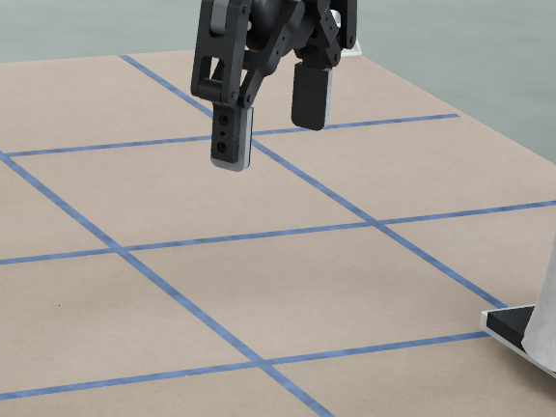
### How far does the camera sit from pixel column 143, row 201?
~222 cm.

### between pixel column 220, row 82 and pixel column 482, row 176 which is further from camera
Pixel column 482, row 176.

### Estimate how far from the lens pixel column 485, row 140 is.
~246 cm.

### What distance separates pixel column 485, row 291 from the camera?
~208 cm.

